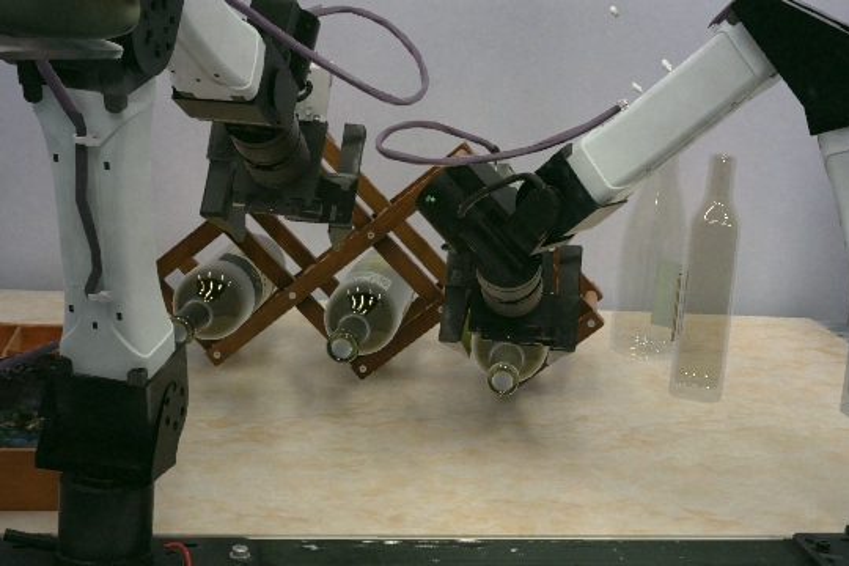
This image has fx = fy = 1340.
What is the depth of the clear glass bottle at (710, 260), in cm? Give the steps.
Real size ≈ 25.9 cm
Edges: (694, 400), (723, 154)
Size in the image = √((723 − 694)² + (400 − 154)²) = 248 px
Distance from the camera = focal length × real size / size in the image = 1340 × 25.9 / 248 = 139.9 cm
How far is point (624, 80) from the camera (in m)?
1.710
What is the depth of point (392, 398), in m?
1.346
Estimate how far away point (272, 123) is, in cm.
105.0
